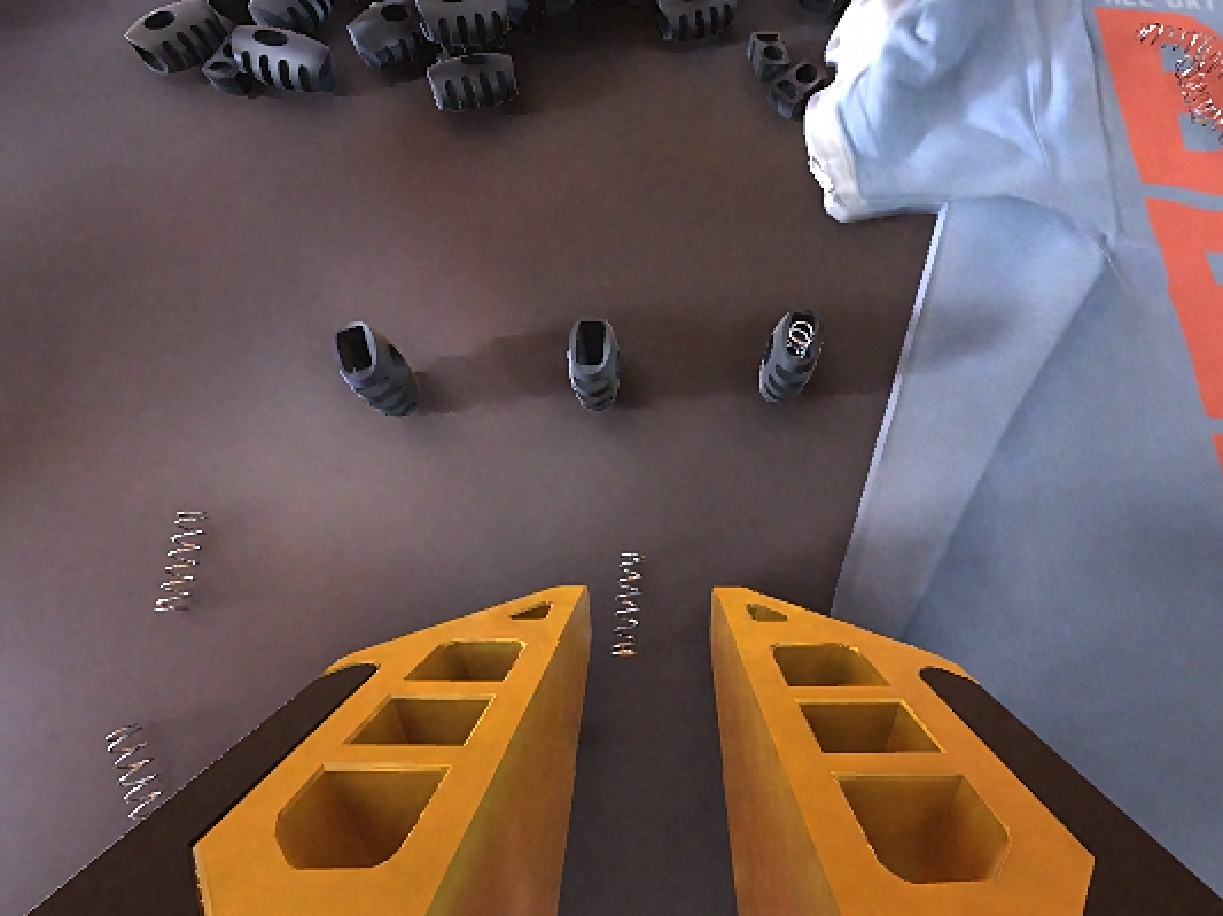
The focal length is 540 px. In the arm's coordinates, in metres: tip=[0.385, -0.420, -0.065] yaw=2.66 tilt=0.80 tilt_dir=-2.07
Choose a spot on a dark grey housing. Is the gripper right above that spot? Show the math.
Dark grey housing: pixel (363, 343)
Going straight down, the gripper lands at: (647, 610)
Gap right in the image ≈ -0.055 m
Gap up in the image ≈ 0.050 m
Image right, in the arm's axes = (cos(yaw), sin(yaw)) = (cos(2.66), sin(2.66)) = (-0.886, 0.463)
Image up, in the arm's axes = (-sin(yaw), cos(yaw)) = (-0.463, -0.886)
Move = gap right × image right + gap up × image up = -0.055 × (-0.886, 0.463) + 0.050 × (-0.463, -0.886) = (0.026, -0.070) m
Target = tip + move = (0.385, -0.420) + (0.026, -0.070) = (0.411, -0.490) m
Distance to move = √(0.026² + (-0.070)²) = 0.075 m
Lined up (within 0.02 m)? 0.075 ≥ 0.02, so no
